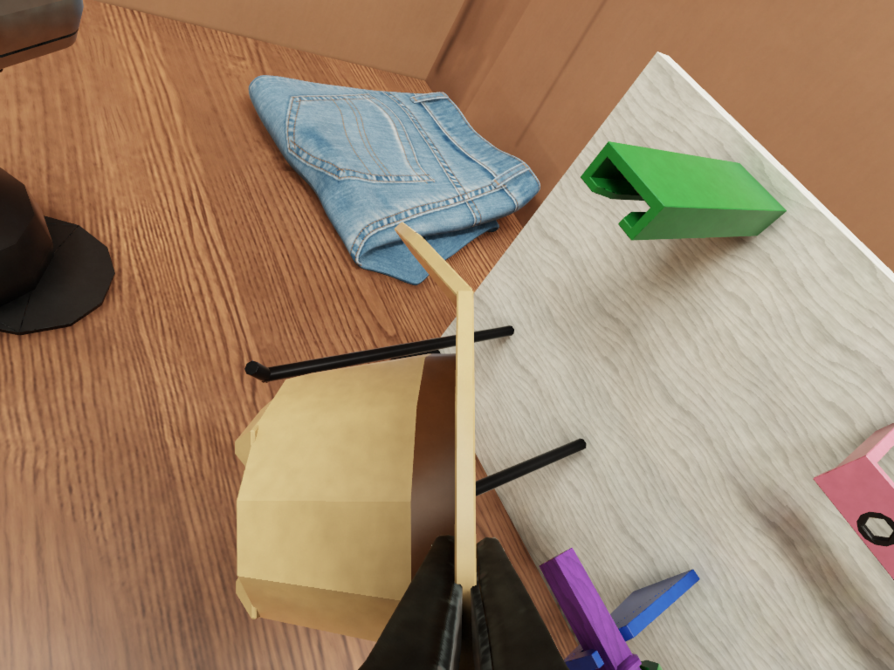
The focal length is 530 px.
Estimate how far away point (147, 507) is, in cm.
30.0
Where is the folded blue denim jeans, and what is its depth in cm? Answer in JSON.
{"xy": [393, 166], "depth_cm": 54.9}
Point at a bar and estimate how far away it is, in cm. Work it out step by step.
Position in the image: (602, 630)
Opposite edges: (571, 628), (605, 607)
Size in the image = sqrt((605 - 571)**2 + (628 - 607)**2) = 40 px
Physical size ~ 1.9 cm
Distance from the camera = focal length * physical size / size in the image = 530 * 1.9 / 40 = 25.2 cm
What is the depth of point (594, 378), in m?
0.33
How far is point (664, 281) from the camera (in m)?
0.29
